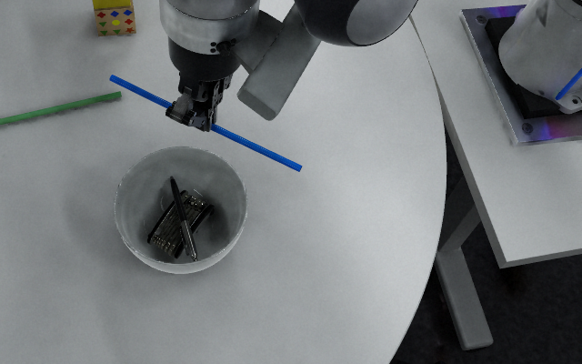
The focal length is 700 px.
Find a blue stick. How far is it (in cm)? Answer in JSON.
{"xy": [253, 146], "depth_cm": 78.8}
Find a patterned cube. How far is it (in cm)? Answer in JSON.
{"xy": [125, 15], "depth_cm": 96.9}
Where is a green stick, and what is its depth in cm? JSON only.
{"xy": [97, 98], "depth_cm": 93.6}
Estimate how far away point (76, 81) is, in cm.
95.6
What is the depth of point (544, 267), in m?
1.721
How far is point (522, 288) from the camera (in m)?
1.688
